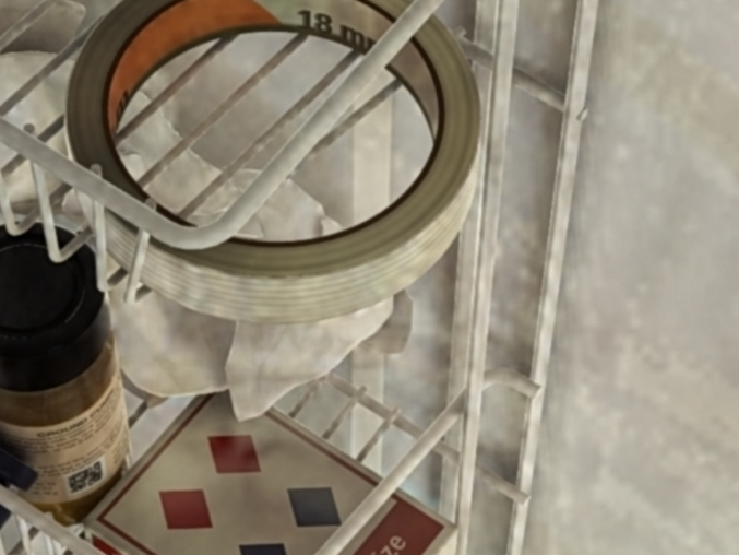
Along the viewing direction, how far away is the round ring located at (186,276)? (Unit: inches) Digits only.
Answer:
20.9
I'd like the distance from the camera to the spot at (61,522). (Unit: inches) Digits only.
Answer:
28.3
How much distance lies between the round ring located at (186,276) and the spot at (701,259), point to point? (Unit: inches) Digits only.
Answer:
5.6
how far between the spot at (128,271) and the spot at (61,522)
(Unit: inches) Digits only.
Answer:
7.6
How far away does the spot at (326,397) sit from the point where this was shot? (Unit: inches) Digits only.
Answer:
31.4
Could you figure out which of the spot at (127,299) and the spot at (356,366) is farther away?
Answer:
spot at (356,366)
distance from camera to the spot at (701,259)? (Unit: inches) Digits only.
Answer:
23.6
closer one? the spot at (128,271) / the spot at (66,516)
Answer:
spot at (128,271)
